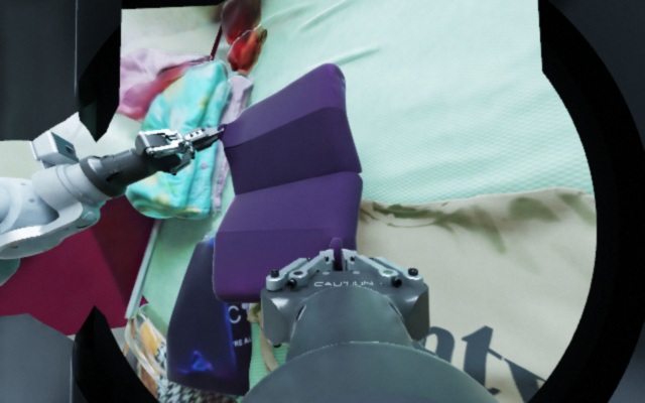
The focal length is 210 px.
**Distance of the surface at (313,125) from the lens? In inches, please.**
11.5 inches

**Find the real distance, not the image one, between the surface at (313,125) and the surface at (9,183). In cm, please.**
40.1 centimetres

